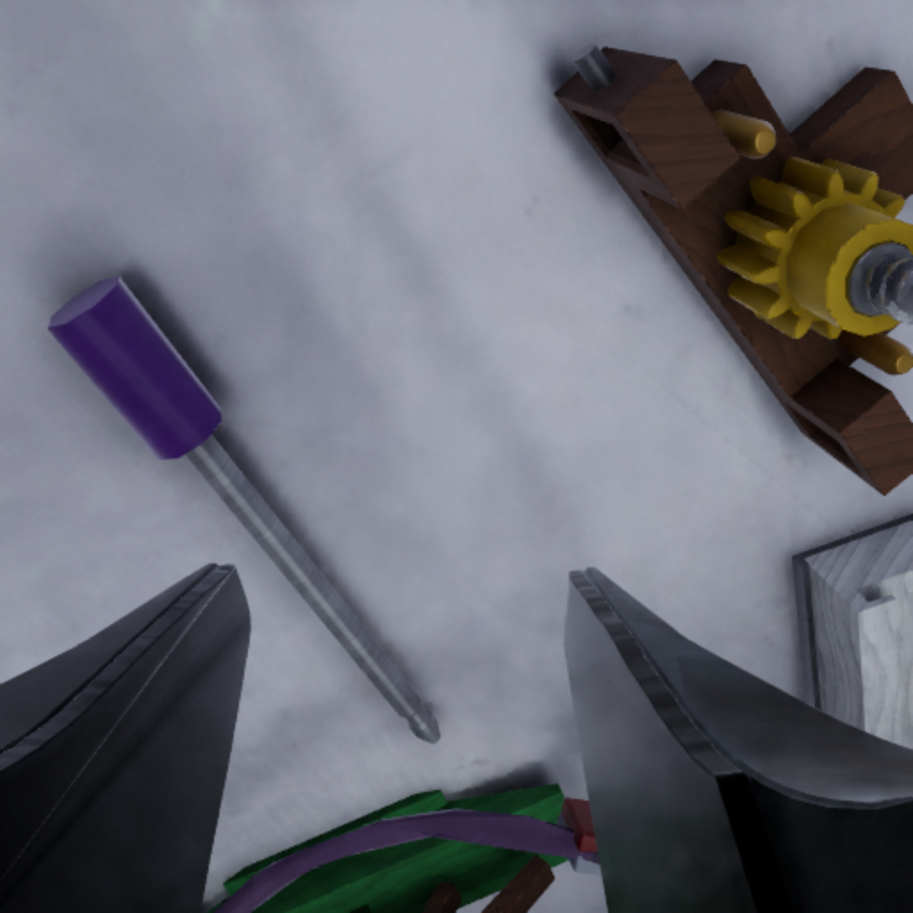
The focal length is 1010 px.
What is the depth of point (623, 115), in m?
0.20
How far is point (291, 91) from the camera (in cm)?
22.4
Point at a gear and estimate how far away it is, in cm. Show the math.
Location: (776, 250)
Endpoints: (799, 338), (832, 158)
Size in the image = √((832 − 799)² + (338 − 158)²) = 183 px
Real size ≈ 4.3 cm
Distance = focal length × real size ÷ size in the image = 1010 × 4.3 ÷ 183 = 23.7 cm
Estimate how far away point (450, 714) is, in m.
0.31
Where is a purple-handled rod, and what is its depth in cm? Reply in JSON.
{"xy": [157, 373], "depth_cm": 22.6}
